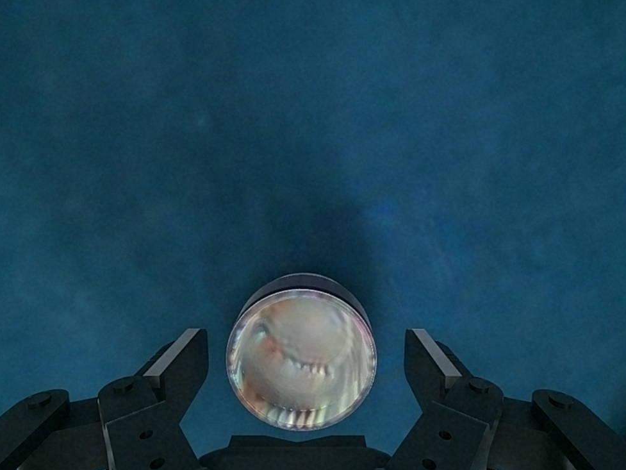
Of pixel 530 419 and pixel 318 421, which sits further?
pixel 318 421

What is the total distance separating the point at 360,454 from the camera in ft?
0.21

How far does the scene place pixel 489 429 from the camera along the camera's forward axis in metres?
0.07

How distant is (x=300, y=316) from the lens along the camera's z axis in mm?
155

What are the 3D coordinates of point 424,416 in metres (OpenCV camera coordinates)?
(0.025, 0.041, 0.068)

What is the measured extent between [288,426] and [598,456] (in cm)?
10.0

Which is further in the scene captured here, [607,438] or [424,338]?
[424,338]

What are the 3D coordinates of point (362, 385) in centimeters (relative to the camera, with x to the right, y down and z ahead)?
(2.0, 6.3, 12.5)

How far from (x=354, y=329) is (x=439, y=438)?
0.291ft

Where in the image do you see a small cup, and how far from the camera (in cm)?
(290,379), 15.3 cm

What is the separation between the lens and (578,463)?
2.53 inches

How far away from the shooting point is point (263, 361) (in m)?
0.15

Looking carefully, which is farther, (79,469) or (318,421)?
(318,421)

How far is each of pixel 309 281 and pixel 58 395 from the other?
8.4 centimetres

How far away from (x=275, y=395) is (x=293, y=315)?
0.118 ft

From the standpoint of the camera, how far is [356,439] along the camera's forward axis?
0.07 m

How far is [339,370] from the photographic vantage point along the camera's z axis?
150mm

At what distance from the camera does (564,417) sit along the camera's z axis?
0.244 ft
